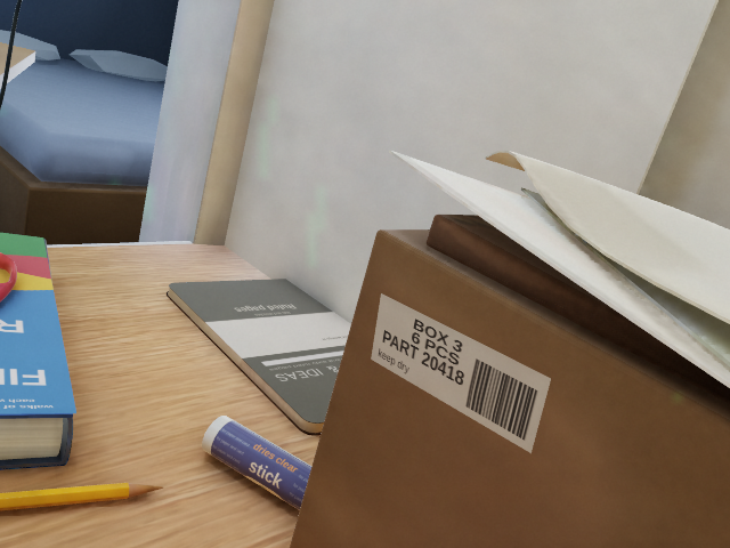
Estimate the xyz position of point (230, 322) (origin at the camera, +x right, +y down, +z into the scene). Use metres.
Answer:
(-0.103, 0.037, 0.508)

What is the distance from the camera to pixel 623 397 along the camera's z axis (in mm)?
182

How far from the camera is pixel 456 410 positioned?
223mm

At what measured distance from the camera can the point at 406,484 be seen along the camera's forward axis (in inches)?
9.49

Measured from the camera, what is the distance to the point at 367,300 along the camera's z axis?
0.824 ft

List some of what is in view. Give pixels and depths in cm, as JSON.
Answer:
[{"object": "glue stick", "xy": [228, 450], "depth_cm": 35.2}, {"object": "grey notebook", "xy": [300, 337], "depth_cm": 51.7}, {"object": "papers", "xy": [673, 299], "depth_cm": 20.3}]

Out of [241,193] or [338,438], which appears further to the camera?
[241,193]

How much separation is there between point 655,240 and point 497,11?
27.6 centimetres

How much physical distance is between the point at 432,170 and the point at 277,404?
0.237 metres

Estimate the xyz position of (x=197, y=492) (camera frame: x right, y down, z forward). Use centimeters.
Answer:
(-8.5, 11.2, 33.8)

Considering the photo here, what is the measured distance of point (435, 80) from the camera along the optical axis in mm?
492

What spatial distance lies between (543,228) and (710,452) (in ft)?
0.304

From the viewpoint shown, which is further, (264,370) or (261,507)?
(264,370)

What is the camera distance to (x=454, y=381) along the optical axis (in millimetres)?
223

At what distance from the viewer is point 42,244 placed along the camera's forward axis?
19.44 inches

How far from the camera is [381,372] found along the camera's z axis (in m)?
0.248

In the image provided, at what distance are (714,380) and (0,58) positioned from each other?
1.681m

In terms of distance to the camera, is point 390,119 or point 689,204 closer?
point 689,204
